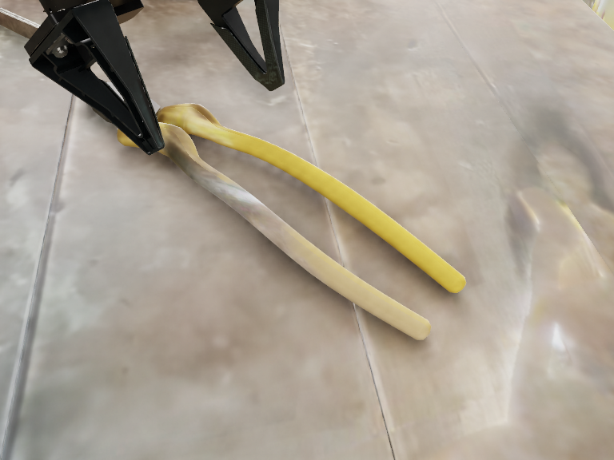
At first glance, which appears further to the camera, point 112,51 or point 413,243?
point 413,243

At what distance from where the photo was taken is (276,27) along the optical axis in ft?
1.304

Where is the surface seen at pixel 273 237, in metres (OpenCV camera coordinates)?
(-0.018, 0.004, 0.353)

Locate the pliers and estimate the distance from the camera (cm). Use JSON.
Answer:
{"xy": [298, 168], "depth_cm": 39.3}

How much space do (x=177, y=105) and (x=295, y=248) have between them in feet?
0.473

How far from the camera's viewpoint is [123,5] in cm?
37.0

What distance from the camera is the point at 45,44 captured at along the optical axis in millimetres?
331

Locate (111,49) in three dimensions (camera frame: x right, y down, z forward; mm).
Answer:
(-95, -88, 316)

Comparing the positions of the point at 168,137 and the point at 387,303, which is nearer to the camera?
the point at 387,303

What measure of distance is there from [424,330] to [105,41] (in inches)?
8.16

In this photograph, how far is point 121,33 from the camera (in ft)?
1.046

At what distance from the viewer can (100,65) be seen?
0.322 meters

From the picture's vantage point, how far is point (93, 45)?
0.314 meters

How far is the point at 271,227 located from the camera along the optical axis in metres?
0.355

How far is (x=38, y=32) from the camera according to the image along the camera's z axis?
0.329m

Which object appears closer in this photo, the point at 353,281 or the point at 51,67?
the point at 353,281

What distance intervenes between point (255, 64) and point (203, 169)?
80mm

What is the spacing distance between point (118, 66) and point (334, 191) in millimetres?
137
